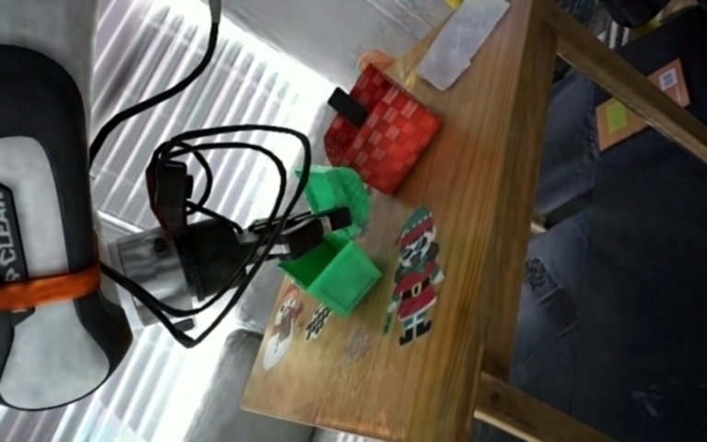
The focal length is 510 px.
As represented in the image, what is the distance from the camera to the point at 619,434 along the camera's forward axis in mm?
829

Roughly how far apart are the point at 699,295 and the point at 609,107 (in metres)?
0.511

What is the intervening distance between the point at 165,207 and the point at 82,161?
0.598 ft

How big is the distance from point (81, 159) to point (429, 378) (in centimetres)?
32.1

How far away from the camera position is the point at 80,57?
249 mm

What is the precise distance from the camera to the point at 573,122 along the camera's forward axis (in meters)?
1.253

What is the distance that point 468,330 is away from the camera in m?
0.427

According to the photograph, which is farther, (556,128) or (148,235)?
(556,128)

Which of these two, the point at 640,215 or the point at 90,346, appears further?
the point at 640,215

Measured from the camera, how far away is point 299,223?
53.0 cm

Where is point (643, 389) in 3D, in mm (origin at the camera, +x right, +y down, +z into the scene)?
(469, 273, 827)

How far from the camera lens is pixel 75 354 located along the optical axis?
12.70 inches

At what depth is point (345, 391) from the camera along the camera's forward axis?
1.803ft

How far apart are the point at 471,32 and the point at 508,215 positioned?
0.283 metres

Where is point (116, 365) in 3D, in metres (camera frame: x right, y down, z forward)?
(-0.165, 0.101, 0.357)

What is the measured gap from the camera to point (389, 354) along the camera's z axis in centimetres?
51.0

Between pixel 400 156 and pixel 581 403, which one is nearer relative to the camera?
pixel 400 156
